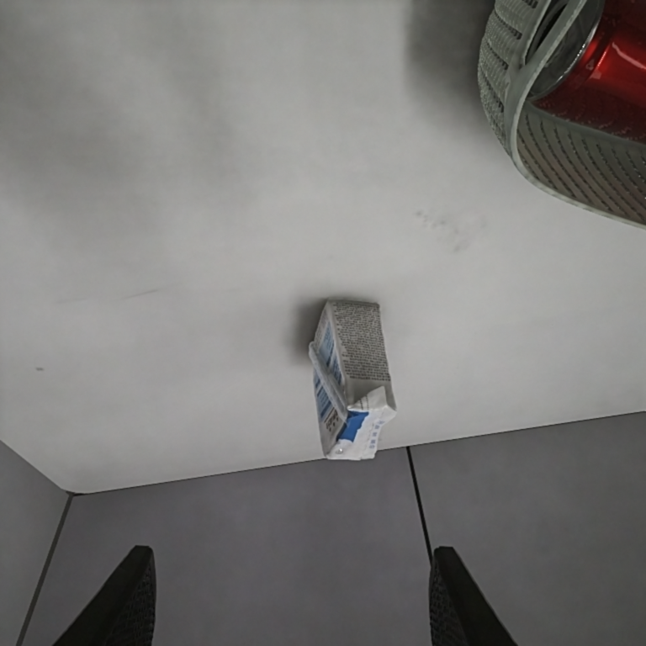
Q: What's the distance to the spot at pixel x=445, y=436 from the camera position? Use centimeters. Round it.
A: 51 centimeters
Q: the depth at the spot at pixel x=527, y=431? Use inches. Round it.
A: 20 inches
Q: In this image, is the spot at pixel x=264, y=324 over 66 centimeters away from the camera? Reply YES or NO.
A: NO
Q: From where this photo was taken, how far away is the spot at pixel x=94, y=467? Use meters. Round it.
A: 0.50 meters
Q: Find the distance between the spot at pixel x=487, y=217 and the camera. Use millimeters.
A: 315 millimeters
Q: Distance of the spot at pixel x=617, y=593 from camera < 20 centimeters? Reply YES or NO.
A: NO
